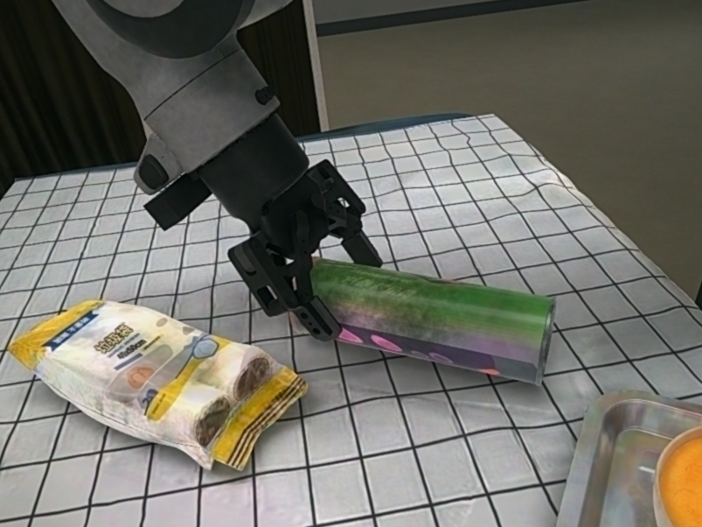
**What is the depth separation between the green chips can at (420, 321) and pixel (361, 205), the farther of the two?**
Pixel (361, 205) is farther by 8.2 cm.

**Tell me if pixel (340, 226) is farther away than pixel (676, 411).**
Yes

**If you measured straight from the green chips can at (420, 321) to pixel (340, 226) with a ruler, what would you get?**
They're about 11.5 cm apart.

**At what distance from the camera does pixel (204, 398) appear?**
Pixel (204, 398) sits about 42.0 cm away.

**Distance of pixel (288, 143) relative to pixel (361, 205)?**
Around 10.9 cm, point to point.

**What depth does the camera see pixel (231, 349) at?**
Looks like 45.4 cm.

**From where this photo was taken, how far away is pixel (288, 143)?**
Estimated at 44.5 cm.

